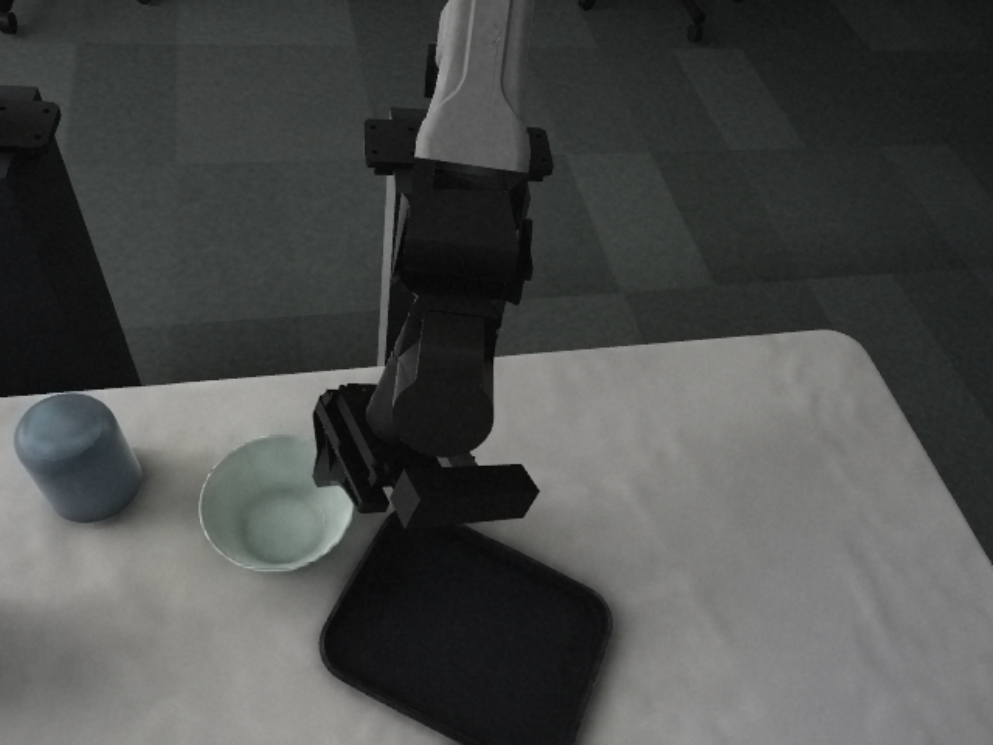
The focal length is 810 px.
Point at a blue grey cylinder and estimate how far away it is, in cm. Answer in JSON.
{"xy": [83, 443], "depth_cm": 58.9}
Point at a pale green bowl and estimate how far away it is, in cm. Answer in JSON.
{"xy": [269, 530], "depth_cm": 66.2}
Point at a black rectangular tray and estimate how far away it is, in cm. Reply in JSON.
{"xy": [511, 634], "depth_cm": 64.4}
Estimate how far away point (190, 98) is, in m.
2.10
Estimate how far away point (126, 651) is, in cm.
59.7
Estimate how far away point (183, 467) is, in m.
0.69
